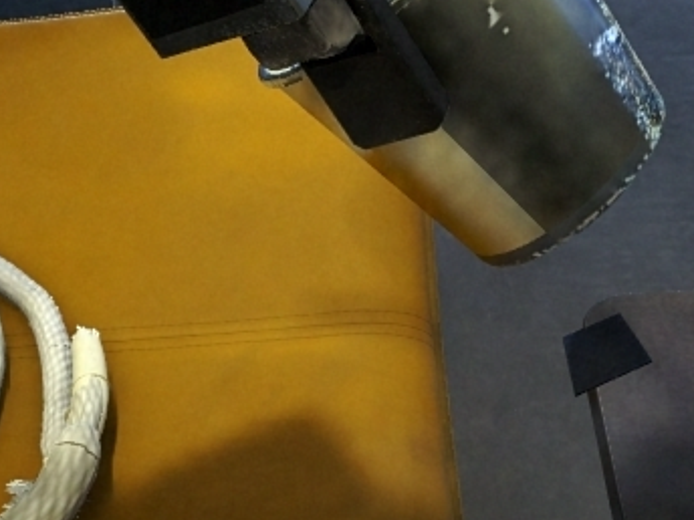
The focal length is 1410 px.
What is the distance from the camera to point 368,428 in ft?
1.881

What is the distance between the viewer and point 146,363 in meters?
0.609

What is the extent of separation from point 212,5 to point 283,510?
0.341 meters

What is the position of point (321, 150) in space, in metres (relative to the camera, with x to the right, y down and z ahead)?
(-0.012, -0.053, 0.685)

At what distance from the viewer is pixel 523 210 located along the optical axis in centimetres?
29.1

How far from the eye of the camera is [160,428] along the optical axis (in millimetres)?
581

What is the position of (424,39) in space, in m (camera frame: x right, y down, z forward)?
(0.015, -0.042, 0.268)

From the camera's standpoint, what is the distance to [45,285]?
25.34 inches

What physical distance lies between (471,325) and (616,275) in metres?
0.185

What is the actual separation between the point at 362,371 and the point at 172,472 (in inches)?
3.50

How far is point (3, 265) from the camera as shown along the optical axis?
0.637 meters

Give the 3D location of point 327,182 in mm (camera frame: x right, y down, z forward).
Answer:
(-9, -37, 672)

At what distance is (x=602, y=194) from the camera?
0.290 metres

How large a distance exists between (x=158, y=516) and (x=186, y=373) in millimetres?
76

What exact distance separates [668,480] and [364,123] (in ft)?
0.967

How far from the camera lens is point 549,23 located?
27.7 cm

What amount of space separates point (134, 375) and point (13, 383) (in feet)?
0.164

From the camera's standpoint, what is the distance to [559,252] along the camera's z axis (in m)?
1.628
